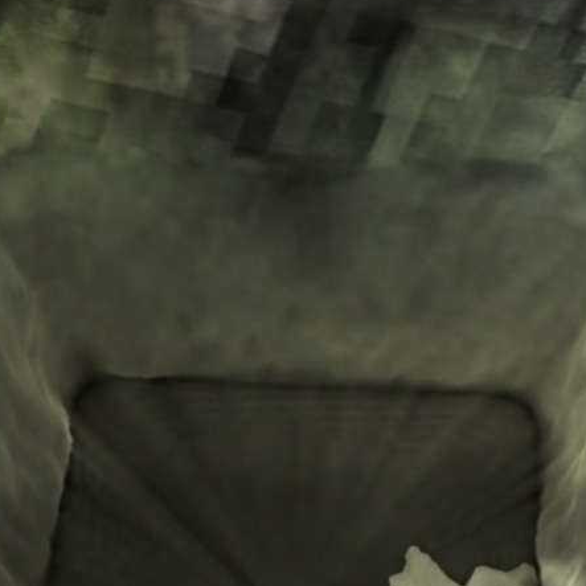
**depth from camera for the spot at x=289, y=250
Answer in a sentence.**
In this image, the depth of the spot at x=289, y=250 is roughly 700 millimetres.

**Quick one: the spot at x=523, y=241 or the spot at x=289, y=49, which is farther out from the camera? Answer in a sentence.**
Ranking the spot at x=289, y=49 and the spot at x=523, y=241 by depth, the farther comes out as the spot at x=523, y=241.

**What's the camera's distance to the spot at x=172, y=323? Answer in a sentence.**
The spot at x=172, y=323 has a depth from the camera of 751 millimetres.

**Estimate the real-world distance between the spot at x=467, y=241 and the spot at x=289, y=250. Answer in a sentence.**
Going straight from the spot at x=467, y=241 to the spot at x=289, y=250 covers 79 millimetres.

**Can you measure the spot at x=230, y=536 to the spot at x=289, y=49? Answer in a sentence.**
distance from the spot at x=230, y=536 to the spot at x=289, y=49 is roughly 277 millimetres

**In this picture, how far from the camera is the spot at x=230, y=536? Answer in a sentence.**
Measured from the camera, the spot at x=230, y=536 is 758 millimetres away.

**How far would I have to move to get from the spot at x=172, y=323 to the spot at x=261, y=113 in a straight line? Answer in a sentence.**
A straight line from the spot at x=172, y=323 to the spot at x=261, y=113 would be 171 millimetres long.

